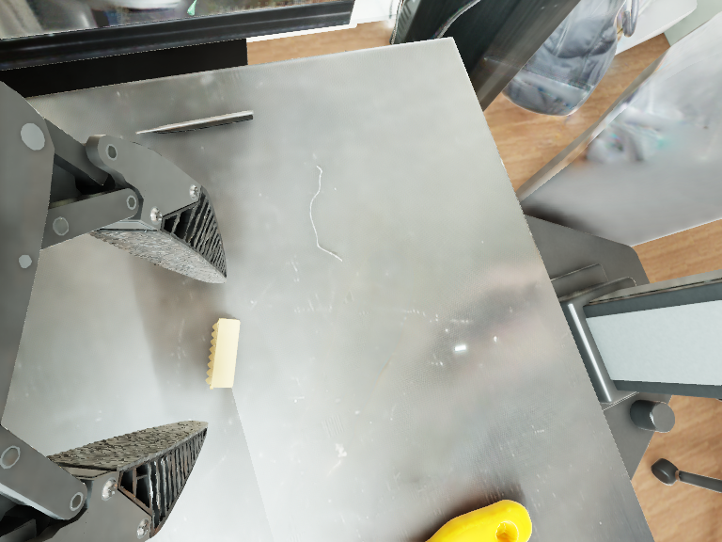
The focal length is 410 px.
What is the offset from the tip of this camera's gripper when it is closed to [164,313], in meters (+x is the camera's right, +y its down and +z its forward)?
(-0.030, -0.016, 0.012)

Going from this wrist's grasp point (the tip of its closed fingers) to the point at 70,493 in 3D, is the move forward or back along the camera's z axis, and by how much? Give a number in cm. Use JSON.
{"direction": "back", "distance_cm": 9.8}

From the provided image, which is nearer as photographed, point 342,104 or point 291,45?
point 342,104

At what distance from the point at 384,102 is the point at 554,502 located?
25.9cm

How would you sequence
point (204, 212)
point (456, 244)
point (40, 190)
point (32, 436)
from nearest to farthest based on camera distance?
point (40, 190) → point (204, 212) → point (32, 436) → point (456, 244)

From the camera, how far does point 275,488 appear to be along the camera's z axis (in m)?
0.20

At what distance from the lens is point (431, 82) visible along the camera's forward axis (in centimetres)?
27.5

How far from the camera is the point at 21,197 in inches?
2.79

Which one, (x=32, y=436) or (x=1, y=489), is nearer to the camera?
(x=1, y=489)

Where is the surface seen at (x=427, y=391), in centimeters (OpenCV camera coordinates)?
(3.7, 6.8, 23.1)

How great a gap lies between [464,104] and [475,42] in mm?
710

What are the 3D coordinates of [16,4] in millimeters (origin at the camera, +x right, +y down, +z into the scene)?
(-294, -227, 352)

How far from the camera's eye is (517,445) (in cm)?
23.7

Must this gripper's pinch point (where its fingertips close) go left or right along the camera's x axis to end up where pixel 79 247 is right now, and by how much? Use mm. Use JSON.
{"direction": "left", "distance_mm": 71}

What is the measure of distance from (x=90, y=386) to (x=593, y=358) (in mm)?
697

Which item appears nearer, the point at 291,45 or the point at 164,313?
the point at 164,313

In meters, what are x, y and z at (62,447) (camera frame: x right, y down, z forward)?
(-0.136, 0.080, 0.188)

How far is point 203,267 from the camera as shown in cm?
17.0

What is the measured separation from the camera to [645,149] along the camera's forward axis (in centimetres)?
72.8

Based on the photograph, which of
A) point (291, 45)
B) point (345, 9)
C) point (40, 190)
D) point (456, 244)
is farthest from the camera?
point (291, 45)

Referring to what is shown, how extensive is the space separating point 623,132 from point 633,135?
1.7 centimetres

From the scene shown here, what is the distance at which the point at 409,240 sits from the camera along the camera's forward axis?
0.25m

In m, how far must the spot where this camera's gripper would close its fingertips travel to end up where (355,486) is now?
0.10

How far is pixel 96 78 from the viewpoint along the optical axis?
0.46 meters

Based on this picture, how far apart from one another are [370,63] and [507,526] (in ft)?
0.92

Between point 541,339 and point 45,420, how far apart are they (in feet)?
0.87

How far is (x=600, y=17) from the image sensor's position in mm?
1005
